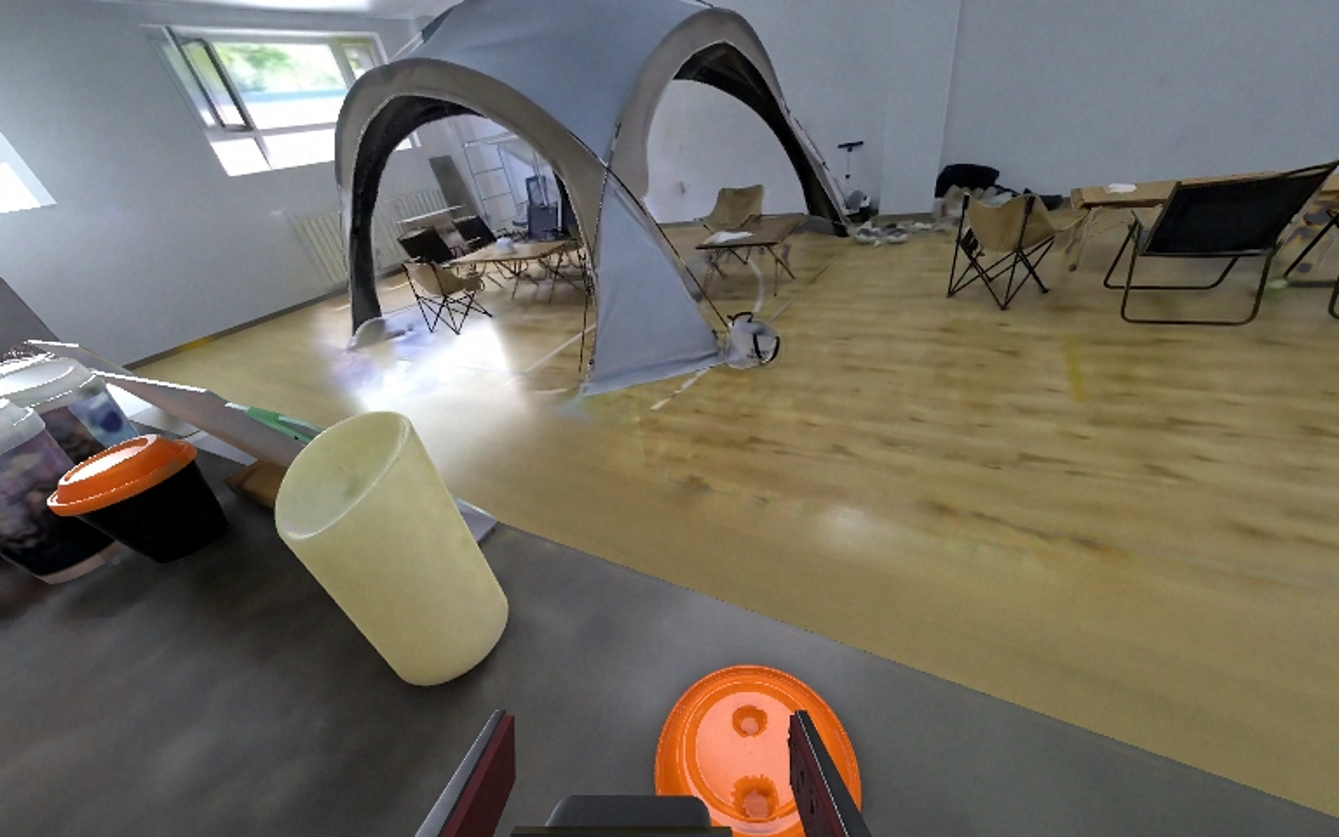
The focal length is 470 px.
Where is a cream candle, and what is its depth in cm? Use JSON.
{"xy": [377, 494], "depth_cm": 21.4}
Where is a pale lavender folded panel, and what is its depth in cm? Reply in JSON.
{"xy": [292, 429], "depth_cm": 27.9}
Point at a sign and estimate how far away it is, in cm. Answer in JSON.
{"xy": [271, 468], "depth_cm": 48.6}
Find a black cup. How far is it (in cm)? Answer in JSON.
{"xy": [189, 508], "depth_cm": 40.8}
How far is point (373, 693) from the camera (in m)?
0.278
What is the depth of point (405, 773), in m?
0.238
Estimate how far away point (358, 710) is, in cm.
27.0
